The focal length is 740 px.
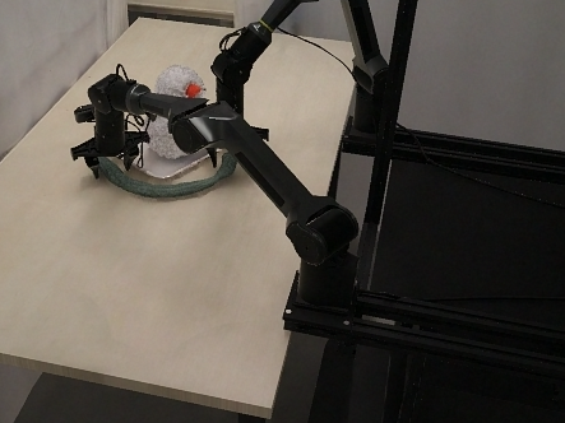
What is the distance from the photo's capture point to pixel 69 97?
73.16 inches

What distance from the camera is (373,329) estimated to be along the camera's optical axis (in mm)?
1212

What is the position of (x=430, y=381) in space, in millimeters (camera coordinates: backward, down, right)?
(-1458, 329, 285)

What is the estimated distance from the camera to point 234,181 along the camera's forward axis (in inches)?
62.54

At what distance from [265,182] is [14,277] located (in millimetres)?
490

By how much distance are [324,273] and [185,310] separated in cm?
25.6

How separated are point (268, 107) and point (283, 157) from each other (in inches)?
9.43

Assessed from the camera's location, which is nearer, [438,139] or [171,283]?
[171,283]

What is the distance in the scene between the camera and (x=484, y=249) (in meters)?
1.437

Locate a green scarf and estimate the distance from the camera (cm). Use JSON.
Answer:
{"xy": [228, 170], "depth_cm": 157.9}

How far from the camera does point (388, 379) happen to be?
1.828 meters

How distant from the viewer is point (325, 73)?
2.057m

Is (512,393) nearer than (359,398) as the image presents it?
Yes

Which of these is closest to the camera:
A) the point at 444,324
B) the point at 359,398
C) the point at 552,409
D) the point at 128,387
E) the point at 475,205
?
the point at 128,387

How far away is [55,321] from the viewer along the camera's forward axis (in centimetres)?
121.3

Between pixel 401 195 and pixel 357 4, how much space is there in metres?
0.399

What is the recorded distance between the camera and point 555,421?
4.711 ft

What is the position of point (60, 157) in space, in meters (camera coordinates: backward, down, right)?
(-1.626, -0.120, -0.491)
